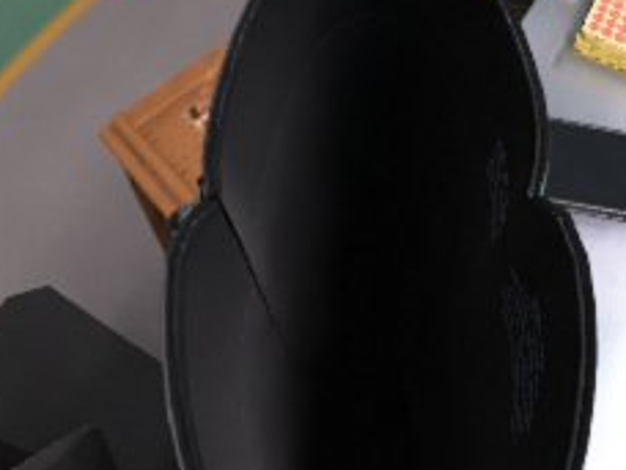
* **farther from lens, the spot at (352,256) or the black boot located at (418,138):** the spot at (352,256)
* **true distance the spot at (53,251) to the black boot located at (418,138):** 1382 mm
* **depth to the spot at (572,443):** 75 mm
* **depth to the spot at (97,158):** 1539 mm
